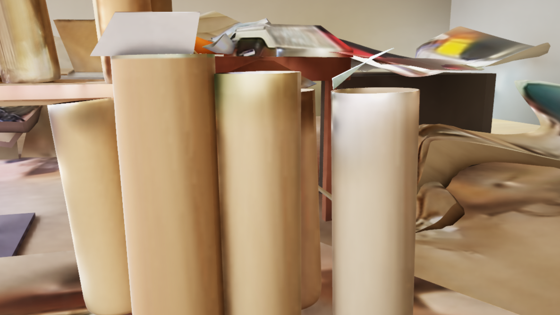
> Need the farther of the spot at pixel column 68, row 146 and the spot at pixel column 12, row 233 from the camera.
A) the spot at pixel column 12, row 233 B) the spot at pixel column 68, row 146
A
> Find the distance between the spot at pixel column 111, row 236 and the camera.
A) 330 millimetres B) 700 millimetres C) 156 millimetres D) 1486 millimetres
B
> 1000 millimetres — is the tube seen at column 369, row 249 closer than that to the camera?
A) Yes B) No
A
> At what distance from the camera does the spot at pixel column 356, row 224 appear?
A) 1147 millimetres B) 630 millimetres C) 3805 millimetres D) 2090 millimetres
B
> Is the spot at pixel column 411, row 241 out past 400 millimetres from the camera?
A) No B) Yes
B
